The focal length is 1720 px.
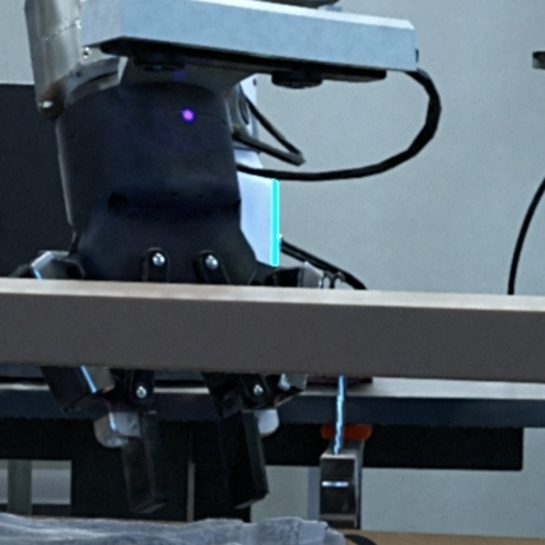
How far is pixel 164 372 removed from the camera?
1.054 meters

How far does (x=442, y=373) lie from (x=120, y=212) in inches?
14.39

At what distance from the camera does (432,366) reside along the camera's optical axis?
14.27 inches

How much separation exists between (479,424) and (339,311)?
0.655 m

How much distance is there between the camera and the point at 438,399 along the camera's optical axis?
1007 mm

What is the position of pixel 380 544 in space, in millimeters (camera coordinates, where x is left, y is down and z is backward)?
(-54, 136, -858)

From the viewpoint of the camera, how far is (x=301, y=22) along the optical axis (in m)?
0.678

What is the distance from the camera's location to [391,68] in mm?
701

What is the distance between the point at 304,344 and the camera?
1.197 ft

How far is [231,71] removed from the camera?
0.720m

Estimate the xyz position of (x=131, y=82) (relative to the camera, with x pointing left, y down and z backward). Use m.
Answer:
(0.057, -0.077, -0.710)

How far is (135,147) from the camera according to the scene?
2.311 ft

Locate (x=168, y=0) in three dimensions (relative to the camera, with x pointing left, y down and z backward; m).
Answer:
(0.039, -0.101, -0.648)

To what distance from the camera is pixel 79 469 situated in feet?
3.558
